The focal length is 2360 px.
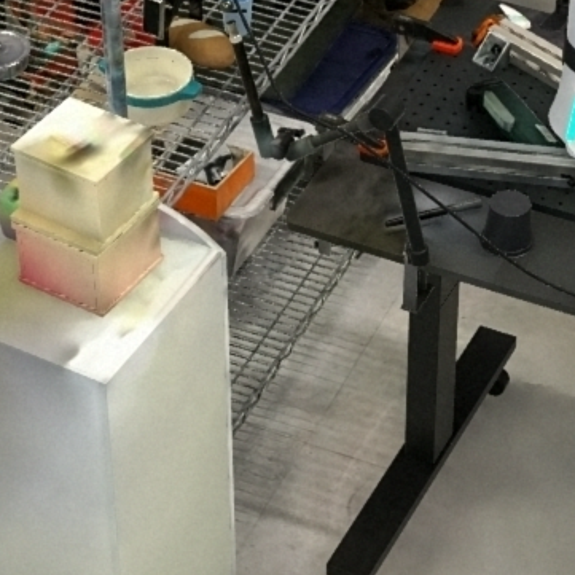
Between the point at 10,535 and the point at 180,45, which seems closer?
the point at 10,535

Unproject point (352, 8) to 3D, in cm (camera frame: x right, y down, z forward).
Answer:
(11.9, -50.6, 426.9)

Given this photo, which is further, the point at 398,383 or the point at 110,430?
the point at 398,383

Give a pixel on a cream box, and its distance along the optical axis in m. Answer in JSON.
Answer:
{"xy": [67, 171], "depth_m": 2.785}

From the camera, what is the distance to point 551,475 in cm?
386.6

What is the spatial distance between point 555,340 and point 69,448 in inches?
54.98

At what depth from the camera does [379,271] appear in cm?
425.3

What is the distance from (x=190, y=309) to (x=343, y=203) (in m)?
0.34

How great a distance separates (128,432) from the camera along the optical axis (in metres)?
2.92

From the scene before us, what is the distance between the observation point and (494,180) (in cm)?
320.7

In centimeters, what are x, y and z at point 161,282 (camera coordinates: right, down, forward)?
(-15.7, -0.6, 294.7)

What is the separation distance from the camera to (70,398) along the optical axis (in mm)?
2866

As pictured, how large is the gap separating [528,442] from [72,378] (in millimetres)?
1277

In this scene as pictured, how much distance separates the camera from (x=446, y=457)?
12.427ft

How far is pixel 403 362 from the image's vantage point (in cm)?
407.2

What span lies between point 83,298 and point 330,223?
0.42m

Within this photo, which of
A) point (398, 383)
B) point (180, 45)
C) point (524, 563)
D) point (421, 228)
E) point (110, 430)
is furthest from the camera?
point (398, 383)

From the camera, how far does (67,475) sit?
2.96m
